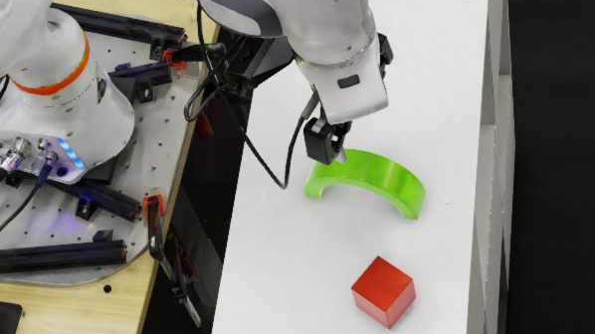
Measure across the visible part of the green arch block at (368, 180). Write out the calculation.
Real span ≈ 14.2 cm
Endpoints: (311, 168), (426, 193)
Span in pixels = sqrt((426 - 311)^2 + (193 - 168)^2) = 118 px
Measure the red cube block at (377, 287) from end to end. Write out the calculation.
Real span ≈ 7.0 cm
Endpoints: (361, 274), (406, 310)
Span in pixels = sqrt((406 - 361)^2 + (310 - 274)^2) = 58 px
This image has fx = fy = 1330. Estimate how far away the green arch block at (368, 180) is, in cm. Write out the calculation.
Distance = focal length * real span / span in pixels = 1330 * 14.2 / 118 = 160.1 cm
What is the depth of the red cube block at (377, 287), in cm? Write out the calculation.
Distance = focal length * real span / span in pixels = 1330 * 7.0 / 58 = 160.5 cm
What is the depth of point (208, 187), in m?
2.738
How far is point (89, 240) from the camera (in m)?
1.843
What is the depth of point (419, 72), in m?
1.710
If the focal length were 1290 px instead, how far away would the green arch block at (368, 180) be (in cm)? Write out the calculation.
Distance = focal length * real span / span in pixels = 1290 * 14.2 / 118 = 155.2 cm
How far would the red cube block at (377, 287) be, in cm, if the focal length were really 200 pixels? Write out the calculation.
Distance = focal length * real span / span in pixels = 200 * 7.0 / 58 = 24.1 cm
